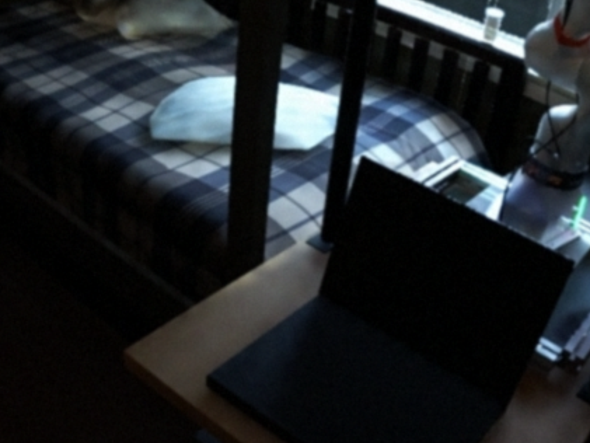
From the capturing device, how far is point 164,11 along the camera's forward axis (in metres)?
2.350

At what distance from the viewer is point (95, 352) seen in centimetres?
216.0

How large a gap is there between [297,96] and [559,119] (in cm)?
80.1

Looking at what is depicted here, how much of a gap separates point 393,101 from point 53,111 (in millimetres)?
950

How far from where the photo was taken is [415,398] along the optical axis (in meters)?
1.030

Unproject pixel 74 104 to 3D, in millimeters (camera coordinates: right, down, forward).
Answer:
(-598, -322, 1939)

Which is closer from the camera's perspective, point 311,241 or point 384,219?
point 384,219

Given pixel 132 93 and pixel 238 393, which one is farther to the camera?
pixel 132 93

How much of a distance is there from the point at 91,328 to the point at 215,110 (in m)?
0.864

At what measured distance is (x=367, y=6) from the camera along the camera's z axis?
1.112 m

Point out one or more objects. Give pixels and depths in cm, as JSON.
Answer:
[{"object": "laptop", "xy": [423, 397], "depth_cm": 103.4}]

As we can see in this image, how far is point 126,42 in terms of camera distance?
2.318 m

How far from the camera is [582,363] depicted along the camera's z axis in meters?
1.100

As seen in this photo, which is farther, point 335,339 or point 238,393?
point 335,339

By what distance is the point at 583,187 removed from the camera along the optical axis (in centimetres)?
188.1

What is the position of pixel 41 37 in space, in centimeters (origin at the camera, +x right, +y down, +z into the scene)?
(-84.8, -62.2, 233.1)

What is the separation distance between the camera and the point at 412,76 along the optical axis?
7.365 ft

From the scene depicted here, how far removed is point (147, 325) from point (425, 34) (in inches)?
46.02
